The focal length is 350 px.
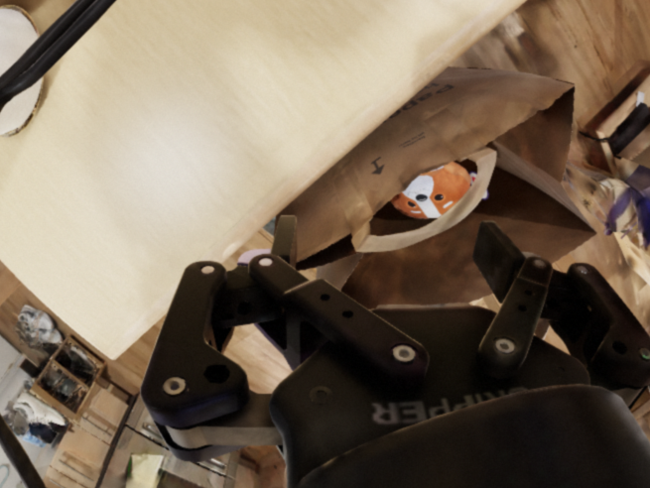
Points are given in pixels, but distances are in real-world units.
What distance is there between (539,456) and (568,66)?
1333 mm

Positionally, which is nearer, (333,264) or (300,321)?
(300,321)

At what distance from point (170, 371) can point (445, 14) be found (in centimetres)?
30.4

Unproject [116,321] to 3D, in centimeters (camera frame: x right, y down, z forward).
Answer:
(-27.9, 11.3, 41.6)

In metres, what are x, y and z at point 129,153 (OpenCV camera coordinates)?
(-0.189, -0.084, 0.297)

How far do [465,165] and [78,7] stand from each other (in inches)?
22.92

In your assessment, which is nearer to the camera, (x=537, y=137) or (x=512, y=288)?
(x=512, y=288)

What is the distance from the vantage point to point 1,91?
0.202 feet

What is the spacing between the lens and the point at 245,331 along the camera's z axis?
1472 mm

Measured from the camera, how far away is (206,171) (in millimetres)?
308

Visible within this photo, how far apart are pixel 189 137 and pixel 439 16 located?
243 millimetres

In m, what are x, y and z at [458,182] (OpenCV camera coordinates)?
(0.150, -0.067, 0.372)

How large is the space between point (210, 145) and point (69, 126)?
0.528 ft

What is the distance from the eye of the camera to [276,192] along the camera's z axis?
0.32 m

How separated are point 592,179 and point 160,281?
3.898 ft

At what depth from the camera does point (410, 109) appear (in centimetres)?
33.4

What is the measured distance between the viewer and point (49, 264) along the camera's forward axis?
1.216 feet

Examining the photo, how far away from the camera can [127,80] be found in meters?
0.26

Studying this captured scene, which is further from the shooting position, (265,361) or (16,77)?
(265,361)

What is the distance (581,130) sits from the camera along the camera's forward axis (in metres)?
1.00

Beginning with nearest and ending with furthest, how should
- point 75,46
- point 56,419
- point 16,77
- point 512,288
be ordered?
point 16,77, point 512,288, point 75,46, point 56,419

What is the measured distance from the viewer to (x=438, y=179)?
0.37 meters

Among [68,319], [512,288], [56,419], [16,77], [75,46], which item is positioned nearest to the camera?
[16,77]
